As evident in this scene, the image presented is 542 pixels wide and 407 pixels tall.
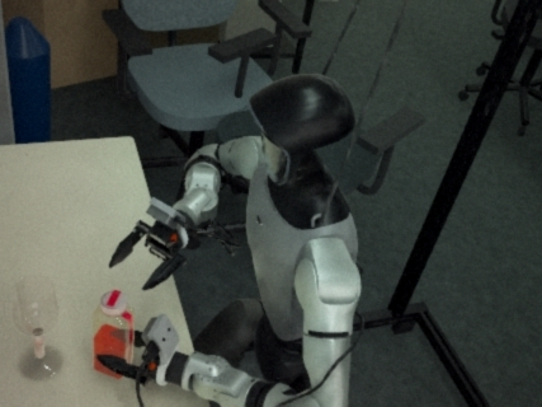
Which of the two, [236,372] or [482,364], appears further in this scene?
[482,364]

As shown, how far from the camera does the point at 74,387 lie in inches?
40.93

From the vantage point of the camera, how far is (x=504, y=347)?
7.413 feet

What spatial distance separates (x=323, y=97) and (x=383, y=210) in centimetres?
191.6

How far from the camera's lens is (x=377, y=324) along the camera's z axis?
6.972 feet

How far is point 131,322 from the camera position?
1002mm

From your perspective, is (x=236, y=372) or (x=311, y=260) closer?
(x=311, y=260)

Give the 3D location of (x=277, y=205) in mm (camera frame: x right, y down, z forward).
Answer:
(9, 3, 982)

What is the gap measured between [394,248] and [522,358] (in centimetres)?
59.9

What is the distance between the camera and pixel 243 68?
2196 millimetres

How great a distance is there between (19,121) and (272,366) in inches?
60.39

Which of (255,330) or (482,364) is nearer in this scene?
(255,330)

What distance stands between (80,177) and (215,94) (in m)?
0.929

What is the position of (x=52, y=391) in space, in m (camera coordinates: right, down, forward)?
(-0.338, 0.290, 1.028)

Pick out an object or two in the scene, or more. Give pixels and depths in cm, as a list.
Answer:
- bottle (114, 340): 100.0 cm
- clear wine glass (39, 296): 99.6 cm

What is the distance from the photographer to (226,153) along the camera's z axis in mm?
1174

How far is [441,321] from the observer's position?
2304 millimetres

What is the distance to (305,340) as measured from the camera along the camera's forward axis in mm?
910
